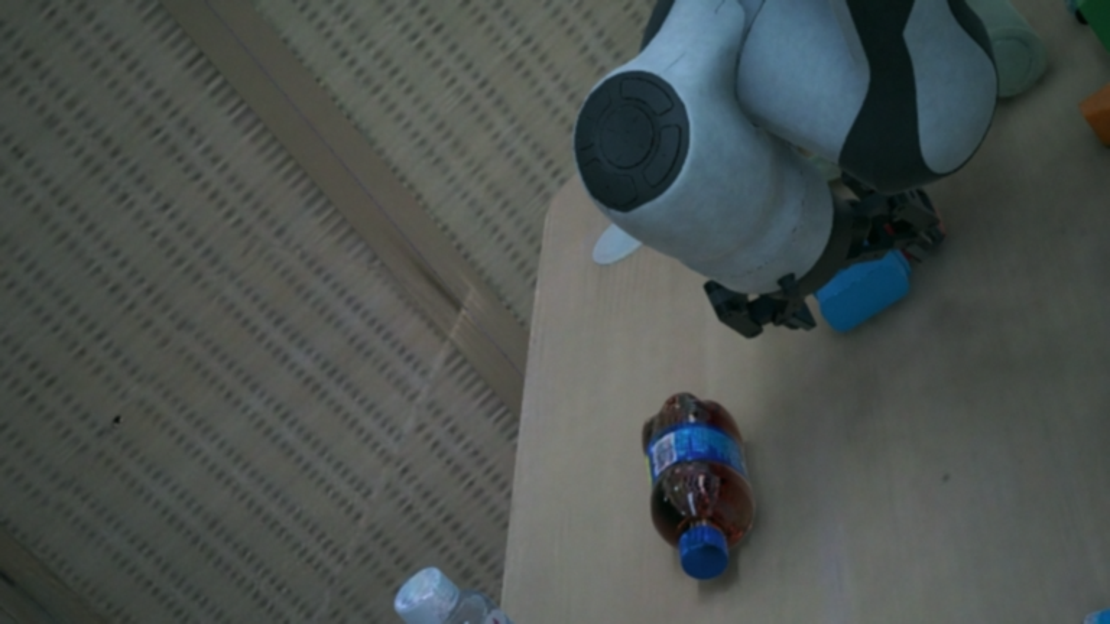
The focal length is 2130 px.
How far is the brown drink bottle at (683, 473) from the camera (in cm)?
136.1
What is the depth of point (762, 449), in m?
1.400
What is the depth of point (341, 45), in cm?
207.0
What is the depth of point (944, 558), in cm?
119.1
